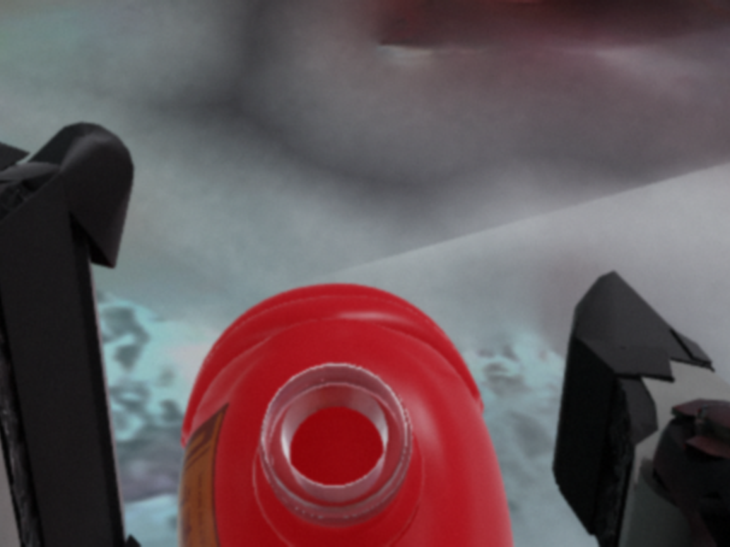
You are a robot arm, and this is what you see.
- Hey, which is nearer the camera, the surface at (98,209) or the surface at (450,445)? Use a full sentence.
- For the surface at (98,209) versus the surface at (450,445), closer to the camera is the surface at (98,209).
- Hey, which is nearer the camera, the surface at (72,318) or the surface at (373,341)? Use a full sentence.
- For the surface at (72,318) versus the surface at (373,341), closer to the camera is the surface at (72,318).
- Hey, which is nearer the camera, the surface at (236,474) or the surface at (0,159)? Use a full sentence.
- For the surface at (236,474) versus the surface at (0,159), closer to the camera is the surface at (0,159).
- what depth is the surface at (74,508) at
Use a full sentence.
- The depth of the surface at (74,508) is 3.4 in.
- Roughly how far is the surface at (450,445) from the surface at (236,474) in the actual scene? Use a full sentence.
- Going straight from the surface at (450,445) to the surface at (236,474) covers 1.7 in.
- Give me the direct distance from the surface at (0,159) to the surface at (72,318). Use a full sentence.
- The Euclidean distance from the surface at (0,159) to the surface at (72,318) measures 0.7 in.
